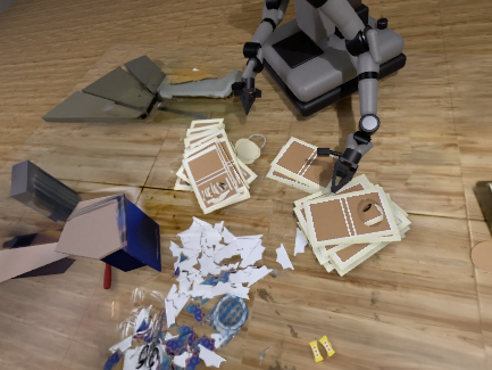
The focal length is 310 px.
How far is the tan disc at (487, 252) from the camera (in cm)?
90.1
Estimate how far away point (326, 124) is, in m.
1.29
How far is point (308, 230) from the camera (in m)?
1.01
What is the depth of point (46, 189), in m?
1.25
